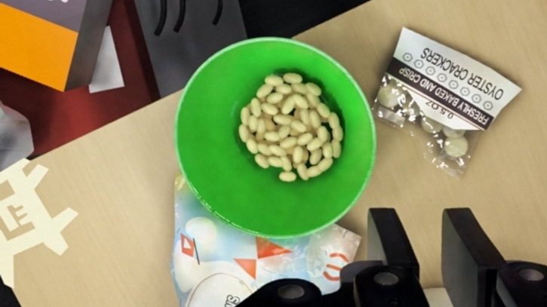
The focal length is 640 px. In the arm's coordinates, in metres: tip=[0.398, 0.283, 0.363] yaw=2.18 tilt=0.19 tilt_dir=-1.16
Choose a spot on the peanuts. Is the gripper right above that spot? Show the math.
Peanuts: pixel (272, 134)
Where the gripper would land: (415, 70)
Offset right in the picture: about -0.117 m
Offset up in the picture: about -0.054 m
Picture right, in the arm's axes = (cos(yaw), sin(yaw)) = (cos(2.18), sin(2.18)) = (-0.572, 0.820)
Picture up, in the arm's axes = (-sin(yaw), cos(yaw)) = (-0.820, -0.572)
Move = offset right * picture right + offset up * picture up = -0.117 * (-0.572, 0.820) + (-0.054) * (-0.820, -0.572) = (0.111, -0.065) m
Target = tip + move = (0.398, 0.283) + (0.111, -0.065) = (0.509, 0.218) m
Distance to move = sqrt(0.111^2 + (-0.065)^2) = 0.129 m
Lined up (within 0.02 m)? 0.129 >= 0.02, so no
